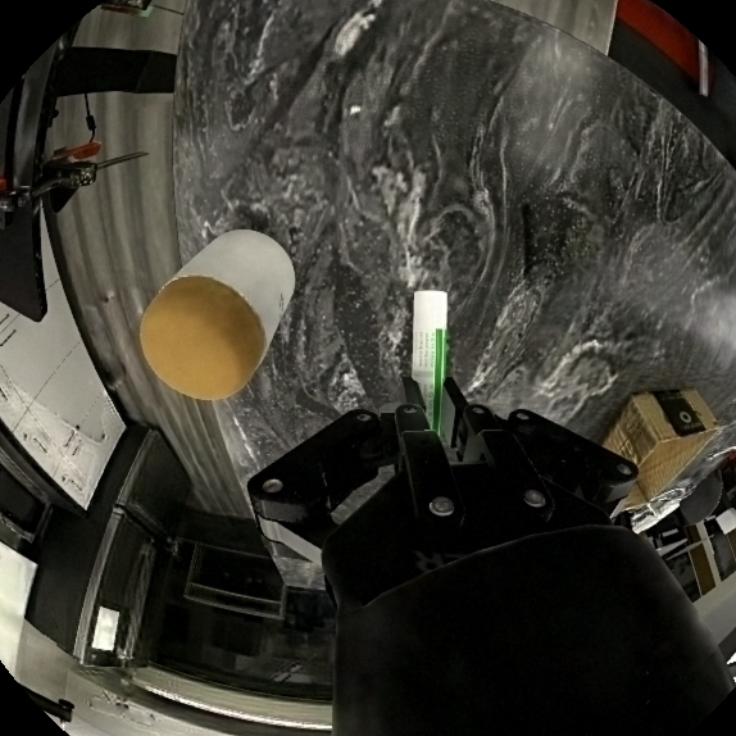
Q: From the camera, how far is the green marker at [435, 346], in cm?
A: 15.5 centimeters
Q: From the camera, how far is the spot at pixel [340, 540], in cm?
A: 6.8 centimeters
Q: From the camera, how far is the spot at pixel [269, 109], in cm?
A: 17.0 centimeters
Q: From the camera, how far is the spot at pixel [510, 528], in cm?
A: 6.9 centimeters
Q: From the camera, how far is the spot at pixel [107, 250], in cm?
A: 115.6 centimeters
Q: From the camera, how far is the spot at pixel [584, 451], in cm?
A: 9.4 centimeters
